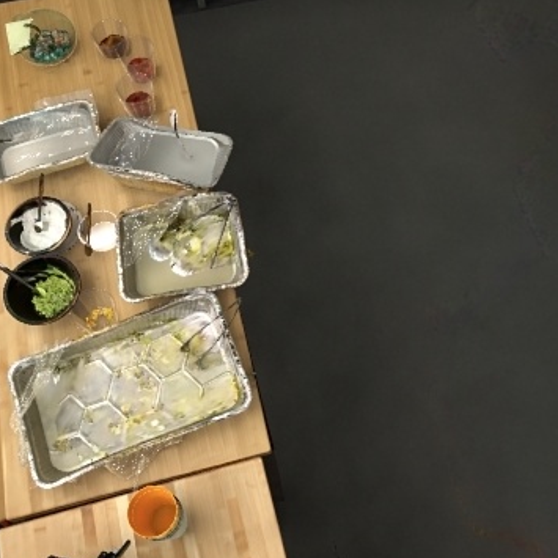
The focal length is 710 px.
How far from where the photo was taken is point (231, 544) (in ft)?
5.048

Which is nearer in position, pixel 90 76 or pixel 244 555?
pixel 244 555

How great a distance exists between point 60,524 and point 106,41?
136.5cm

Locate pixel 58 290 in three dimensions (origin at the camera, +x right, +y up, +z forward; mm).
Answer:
(-547, -27, 1775)

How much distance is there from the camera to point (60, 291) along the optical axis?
1.769m

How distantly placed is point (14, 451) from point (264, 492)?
0.582m

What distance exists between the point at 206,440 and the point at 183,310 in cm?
32.1

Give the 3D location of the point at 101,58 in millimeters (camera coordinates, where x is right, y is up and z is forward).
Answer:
(-528, 654, 2112)

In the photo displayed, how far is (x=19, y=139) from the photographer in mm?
1980

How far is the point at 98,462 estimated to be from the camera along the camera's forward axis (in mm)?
1554

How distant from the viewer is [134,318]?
1.704 m

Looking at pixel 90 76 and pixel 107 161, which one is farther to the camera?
pixel 90 76

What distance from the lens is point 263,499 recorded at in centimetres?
157.5

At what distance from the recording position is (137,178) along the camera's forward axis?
184.5cm

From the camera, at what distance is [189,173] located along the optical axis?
1.932 metres

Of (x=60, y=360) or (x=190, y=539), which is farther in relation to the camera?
(x=60, y=360)

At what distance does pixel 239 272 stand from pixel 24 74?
36.80 inches
